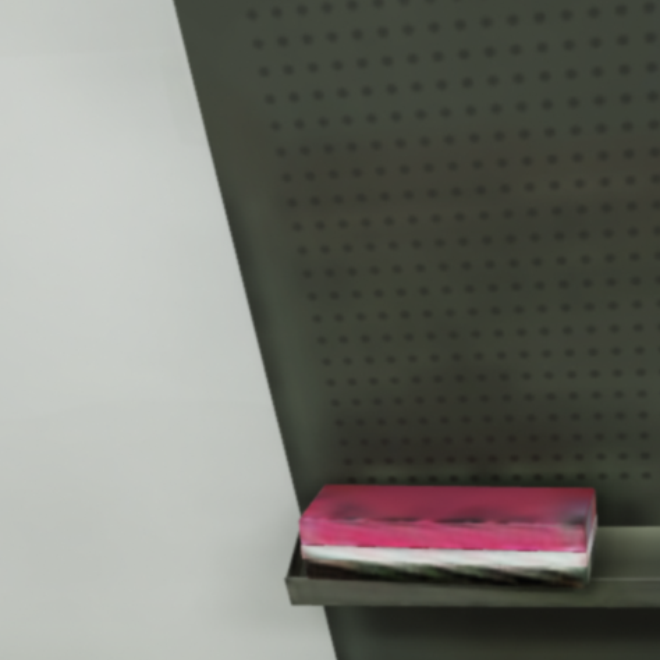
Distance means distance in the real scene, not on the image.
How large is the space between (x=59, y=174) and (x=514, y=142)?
0.20 m

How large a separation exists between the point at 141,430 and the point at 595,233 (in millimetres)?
247

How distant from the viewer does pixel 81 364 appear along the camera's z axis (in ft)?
2.16

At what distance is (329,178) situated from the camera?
1.880 feet

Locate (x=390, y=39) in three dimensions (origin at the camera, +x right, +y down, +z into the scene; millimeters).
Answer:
(23, -112, 532)

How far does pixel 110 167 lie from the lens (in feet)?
1.94

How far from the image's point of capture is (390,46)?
1.752 feet

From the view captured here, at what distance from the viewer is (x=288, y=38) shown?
539mm

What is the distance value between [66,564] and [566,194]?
353 mm

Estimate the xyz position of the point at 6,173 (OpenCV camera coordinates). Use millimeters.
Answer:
(-141, -68, 601)

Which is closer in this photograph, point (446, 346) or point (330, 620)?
point (446, 346)

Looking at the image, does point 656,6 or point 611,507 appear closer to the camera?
point 656,6

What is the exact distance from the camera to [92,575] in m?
0.74

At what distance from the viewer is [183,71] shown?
55.8cm

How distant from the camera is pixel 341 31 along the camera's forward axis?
534 millimetres

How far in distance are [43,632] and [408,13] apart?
1.422 feet

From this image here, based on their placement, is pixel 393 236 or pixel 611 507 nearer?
pixel 393 236
